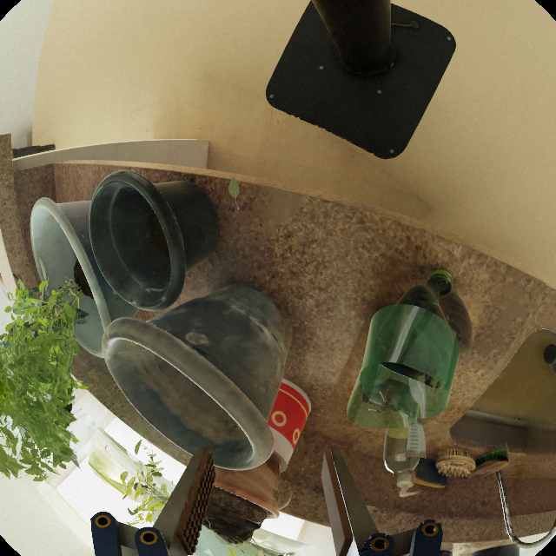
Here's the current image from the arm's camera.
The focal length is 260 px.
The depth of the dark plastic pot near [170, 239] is 0.27 metres.
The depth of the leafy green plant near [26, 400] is 0.31 metres.
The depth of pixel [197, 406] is 0.40 metres.
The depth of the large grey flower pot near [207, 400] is 0.41 metres.
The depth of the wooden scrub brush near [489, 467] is 0.35 metres.
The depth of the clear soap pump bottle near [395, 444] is 0.38 metres.
